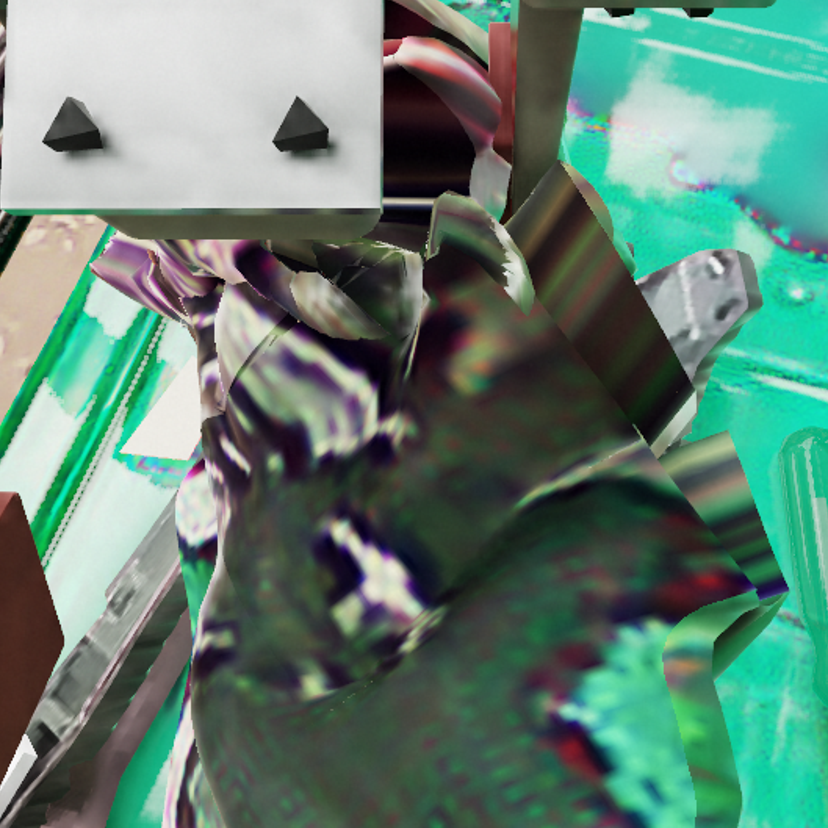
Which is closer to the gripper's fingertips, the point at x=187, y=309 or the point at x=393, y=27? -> The point at x=187, y=309.
